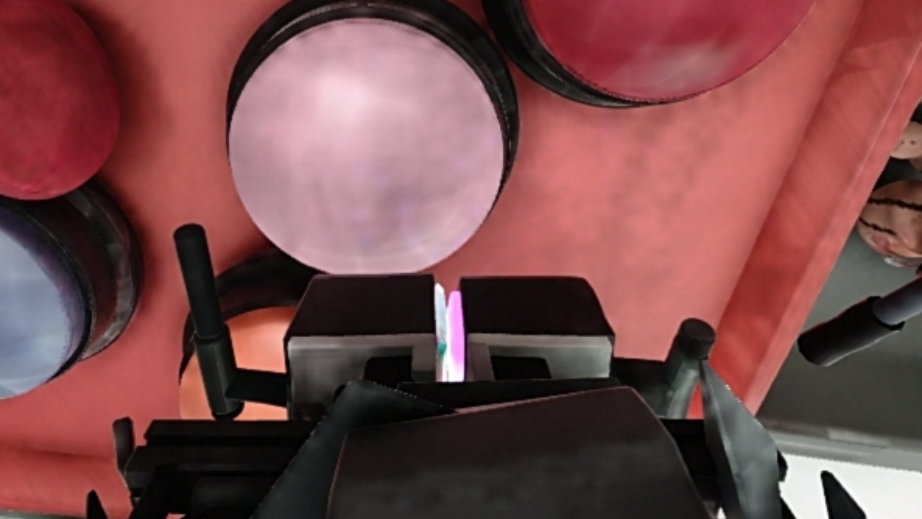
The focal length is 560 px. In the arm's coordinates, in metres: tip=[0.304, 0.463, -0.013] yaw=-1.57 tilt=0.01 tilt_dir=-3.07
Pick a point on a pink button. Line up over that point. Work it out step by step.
Pink button: at (321, 134)
Where the gripper would land: (441, 247)
Gap right in the image ≈ -0.030 m
Gap up in the image ≈ 0.035 m
Image right, in the arm's axes = (cos(yaw), sin(yaw)) = (cos(-1.57), sin(-1.57)) = (0.001, -1.000)
Image up, in the arm's axes = (-sin(yaw), cos(yaw)) = (1.000, 0.001)
Move = gap right * image right + gap up * image up = -0.030 * (0.001, -1.000) + 0.035 * (1.000, 0.001) = (0.035, 0.030) m
New position = tip + move = (0.304, 0.463) + (0.035, 0.030) = (0.339, 0.493) m
Distance to move = sqrt(0.035^2 + 0.030^2) = 0.046 m
Already lined up (within 0.02 m)? 0.046 >= 0.02, so no
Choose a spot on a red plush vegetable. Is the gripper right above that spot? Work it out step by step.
Red plush vegetable: at (10, 86)
Where the gripper would land: (441, 247)
Gap right in the image ≈ -0.101 m
Gap up in the image ≈ 0.047 m
Image right, in the arm's axes = (cos(yaw), sin(yaw)) = (cos(-1.57), sin(-1.57)) = (0.001, -1.000)
Image up, in the arm's axes = (-sin(yaw), cos(yaw)) = (1.000, 0.001)
Move = gap right * image right + gap up * image up = -0.101 * (0.001, -1.000) + 0.047 * (1.000, 0.001) = (0.047, 0.101) m
New position = tip + move = (0.304, 0.463) + (0.047, 0.101) = (0.351, 0.564) m
Distance to move = sqrt(0.047^2 + 0.101^2) = 0.111 m
Lined up (within 0.02 m)? 0.111 >= 0.02, so no
